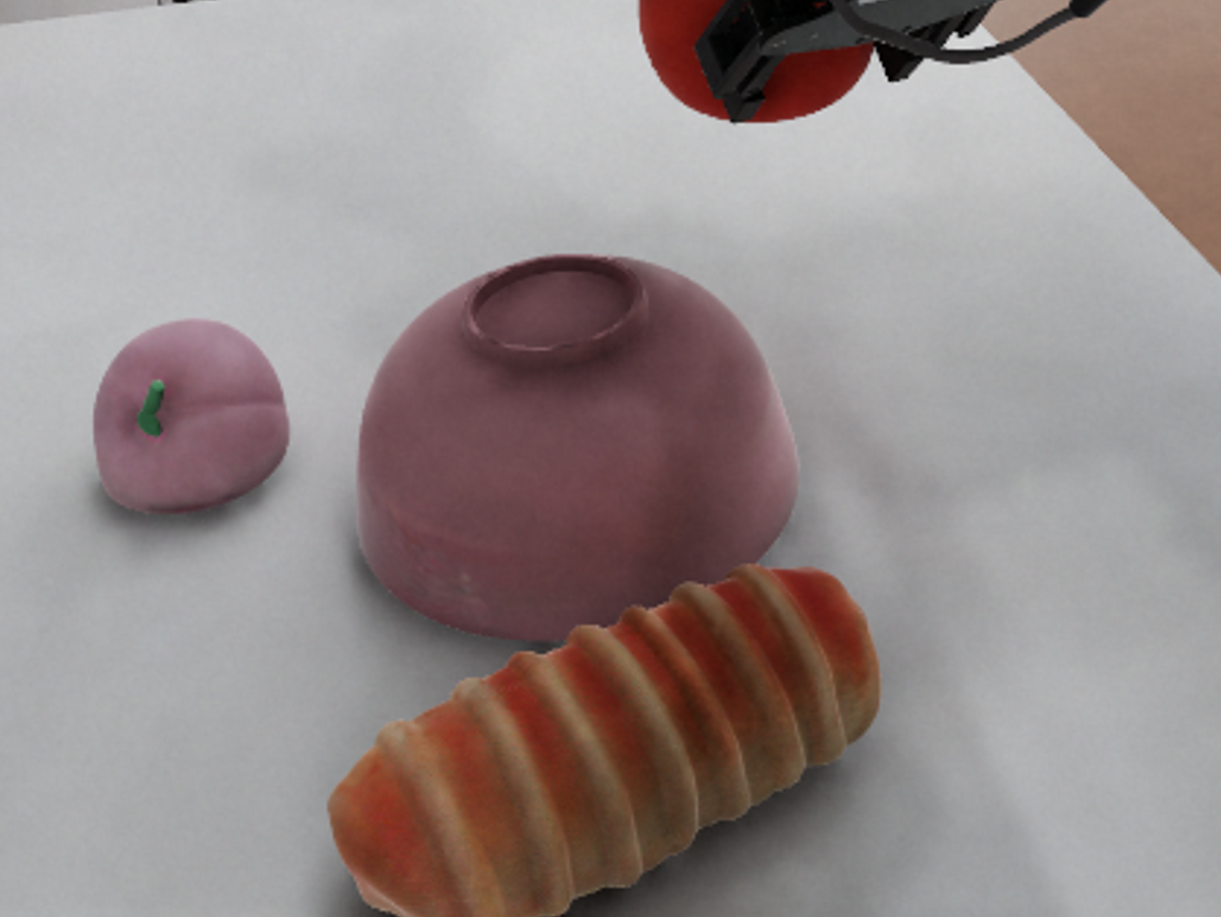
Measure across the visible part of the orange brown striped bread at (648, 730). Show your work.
True span ≈ 14.0 cm
Edge pixels: (353, 879), (866, 622)
Span in pixels = √((866 − 353)² + (879 − 622)²) = 574 px
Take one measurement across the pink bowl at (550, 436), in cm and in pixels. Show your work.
True span ≈ 13.6 cm
Edge pixels: (356, 513), (770, 375)
Span in pixels = √((770 − 356)² + (513 − 375)²) = 436 px
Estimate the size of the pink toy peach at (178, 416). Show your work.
True span ≈ 6.4 cm
Edge pixels: (93, 416), (289, 416)
Span in pixels = 289 − 93 = 196 px
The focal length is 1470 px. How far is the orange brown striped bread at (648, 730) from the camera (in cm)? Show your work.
Depth = focal length × true span ÷ span in pixels = 1470 × 14.0 ÷ 574 = 35.9 cm
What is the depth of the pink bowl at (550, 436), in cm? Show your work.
Depth = focal length × true span ÷ span in pixels = 1470 × 13.6 ÷ 436 = 45.9 cm
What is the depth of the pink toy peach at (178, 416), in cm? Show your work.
Depth = focal length × true span ÷ span in pixels = 1470 × 6.4 ÷ 196 = 48.0 cm
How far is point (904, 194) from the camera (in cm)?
66.6
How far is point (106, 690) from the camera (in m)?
0.431
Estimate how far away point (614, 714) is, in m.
0.364
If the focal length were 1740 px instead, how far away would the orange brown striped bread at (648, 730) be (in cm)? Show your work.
Depth = focal length × true span ÷ span in pixels = 1740 × 14.0 ÷ 574 = 42.4 cm
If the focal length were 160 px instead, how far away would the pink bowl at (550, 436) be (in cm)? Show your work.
Depth = focal length × true span ÷ span in pixels = 160 × 13.6 ÷ 436 = 5.0 cm
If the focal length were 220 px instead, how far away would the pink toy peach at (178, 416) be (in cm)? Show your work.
Depth = focal length × true span ÷ span in pixels = 220 × 6.4 ÷ 196 = 7.2 cm
